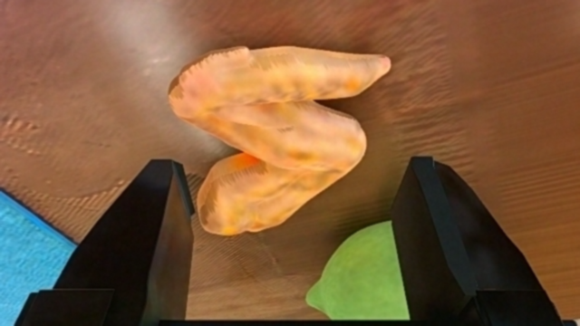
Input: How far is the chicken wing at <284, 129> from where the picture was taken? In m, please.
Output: approx. 0.090 m
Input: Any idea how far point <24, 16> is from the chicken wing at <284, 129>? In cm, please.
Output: approx. 6.5 cm
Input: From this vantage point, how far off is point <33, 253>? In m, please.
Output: approx. 0.151 m
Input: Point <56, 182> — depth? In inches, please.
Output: approx. 5.0 in
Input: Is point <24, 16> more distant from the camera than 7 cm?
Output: yes
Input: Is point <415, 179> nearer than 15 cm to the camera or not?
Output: yes
